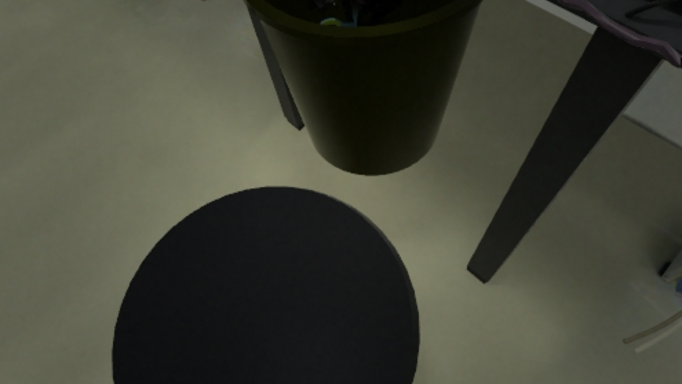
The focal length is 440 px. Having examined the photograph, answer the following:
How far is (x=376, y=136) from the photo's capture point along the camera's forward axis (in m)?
0.587

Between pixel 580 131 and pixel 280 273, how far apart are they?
38.9cm

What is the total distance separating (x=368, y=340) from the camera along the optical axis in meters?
0.528

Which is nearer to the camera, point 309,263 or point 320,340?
point 320,340

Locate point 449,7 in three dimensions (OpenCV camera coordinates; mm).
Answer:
(105, -178, 424)

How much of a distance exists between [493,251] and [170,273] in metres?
0.568

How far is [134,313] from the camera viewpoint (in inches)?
22.49

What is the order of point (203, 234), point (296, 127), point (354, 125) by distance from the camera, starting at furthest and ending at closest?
point (296, 127), point (203, 234), point (354, 125)

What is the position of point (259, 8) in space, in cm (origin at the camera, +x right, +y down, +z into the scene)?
(-8.3, -18.8, 45.0)

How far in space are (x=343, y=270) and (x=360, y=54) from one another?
0.272m

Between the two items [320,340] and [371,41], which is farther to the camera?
[320,340]

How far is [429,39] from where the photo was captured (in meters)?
0.447

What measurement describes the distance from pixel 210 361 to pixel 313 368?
12.7 cm

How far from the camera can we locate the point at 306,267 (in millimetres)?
575

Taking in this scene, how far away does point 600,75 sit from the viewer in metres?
0.401

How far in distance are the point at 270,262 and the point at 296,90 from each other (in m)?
0.228

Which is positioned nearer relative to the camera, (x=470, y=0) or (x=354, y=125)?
(x=470, y=0)

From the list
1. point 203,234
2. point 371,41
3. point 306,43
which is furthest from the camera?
point 203,234

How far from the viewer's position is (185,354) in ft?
1.772

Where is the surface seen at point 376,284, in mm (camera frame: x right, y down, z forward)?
(46, 117, 558)

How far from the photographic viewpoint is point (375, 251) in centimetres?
57.9

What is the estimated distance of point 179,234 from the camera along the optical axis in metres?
0.616
